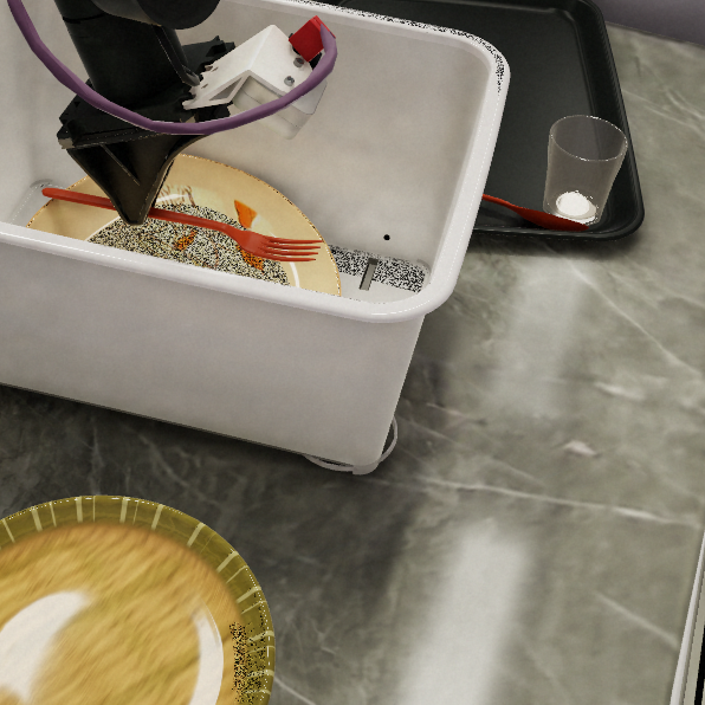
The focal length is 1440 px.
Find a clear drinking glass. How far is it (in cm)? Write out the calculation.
Pixel: (574, 143)
Opposite edges: (547, 157), (614, 178)
Span in the image = sqrt((614 - 547)**2 + (178 - 157)**2) = 70 px
Actual span ~ 5.0 cm
Depth = focal length * actual span / span in the image = 1440 * 5.0 / 70 = 102.9 cm
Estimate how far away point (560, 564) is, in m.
0.822
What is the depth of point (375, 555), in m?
0.815
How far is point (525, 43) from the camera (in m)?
1.235
